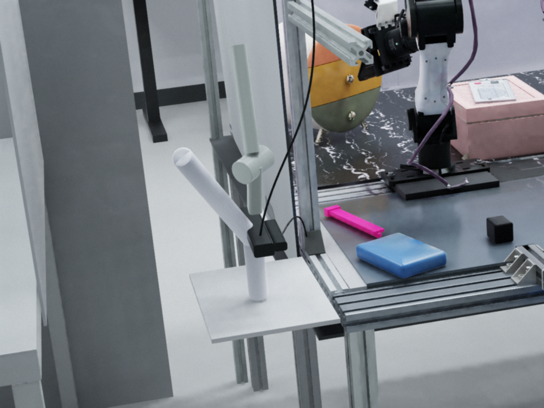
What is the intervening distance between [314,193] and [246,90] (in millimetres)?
359

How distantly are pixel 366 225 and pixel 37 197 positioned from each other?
678 millimetres

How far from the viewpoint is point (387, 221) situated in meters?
2.14

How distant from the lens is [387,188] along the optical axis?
232.1 centimetres

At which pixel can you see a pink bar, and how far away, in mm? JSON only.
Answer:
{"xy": [353, 222], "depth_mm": 2104}

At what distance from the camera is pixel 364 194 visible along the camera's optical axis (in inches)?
90.64

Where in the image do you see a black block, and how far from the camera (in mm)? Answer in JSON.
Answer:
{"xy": [503, 229], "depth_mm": 1971}

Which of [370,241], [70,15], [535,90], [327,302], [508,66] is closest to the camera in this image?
[327,302]

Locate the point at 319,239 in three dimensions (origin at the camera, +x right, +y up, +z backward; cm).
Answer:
(7.9, -5.8, -203.0)

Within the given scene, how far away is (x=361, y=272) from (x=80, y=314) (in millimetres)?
1377

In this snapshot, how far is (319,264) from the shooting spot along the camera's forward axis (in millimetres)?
1974

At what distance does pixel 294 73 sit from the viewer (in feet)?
6.41

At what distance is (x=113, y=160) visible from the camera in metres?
3.03

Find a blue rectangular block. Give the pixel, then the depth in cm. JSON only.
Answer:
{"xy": [399, 260], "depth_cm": 188.5}

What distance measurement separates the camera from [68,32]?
2.92 m

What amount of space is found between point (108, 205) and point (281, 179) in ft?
3.47

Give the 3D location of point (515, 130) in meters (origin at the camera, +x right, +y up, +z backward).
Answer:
(0.482, 0.145, -2.410)

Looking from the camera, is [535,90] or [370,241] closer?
[370,241]

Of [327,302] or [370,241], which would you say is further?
[370,241]

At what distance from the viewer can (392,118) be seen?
9.187 ft
